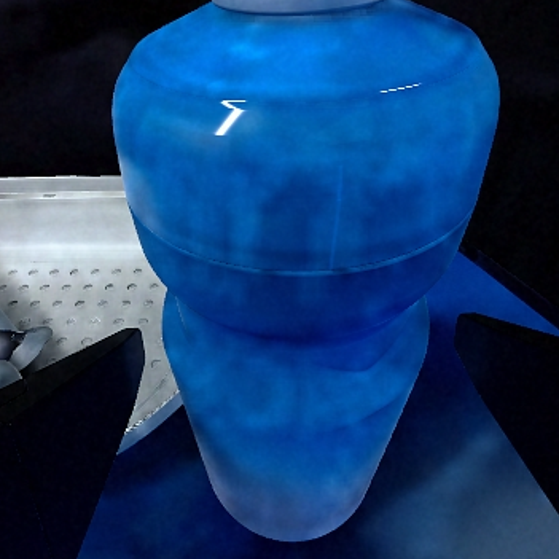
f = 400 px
Must the jaws be moved left so they line up with the point at 132,504? yes
need to line up on the point at 163,387, how much each way
Report lengths in cm. That's 6.4 cm to the left and 8.2 cm down.
How should I move — left/right, up/down — so the gripper aims at the point at 422,556? Report lengths in cm. About 5.8 cm to the right and 11.2 cm down.
How far forward is the point at 163,387, measured from the fingertips along where the gripper points? Report lengths in cm. Approximately 9.4 cm.
